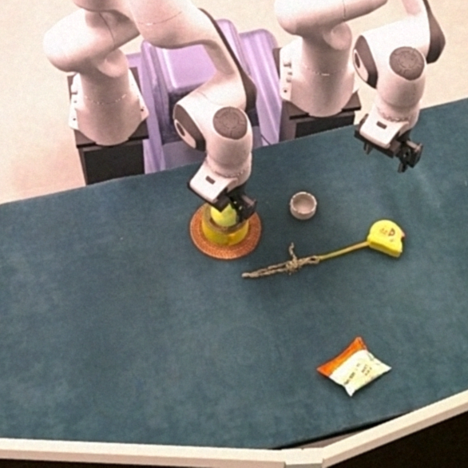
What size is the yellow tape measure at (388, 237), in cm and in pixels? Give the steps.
True span ~ 6.8 cm
Endpoints: (370, 230), (400, 242)
Apparent span = sqrt((400 - 370)**2 + (242 - 230)**2) = 32 px
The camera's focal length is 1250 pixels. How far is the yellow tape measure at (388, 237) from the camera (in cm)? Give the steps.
Distance = focal length * true span / apparent span = 1250 * 6.8 / 32 = 265.6 cm
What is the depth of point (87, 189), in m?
2.830
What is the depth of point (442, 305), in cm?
263.3
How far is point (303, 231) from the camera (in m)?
2.746
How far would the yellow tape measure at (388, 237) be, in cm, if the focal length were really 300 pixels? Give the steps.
Distance = focal length * true span / apparent span = 300 * 6.8 / 32 = 63.8 cm
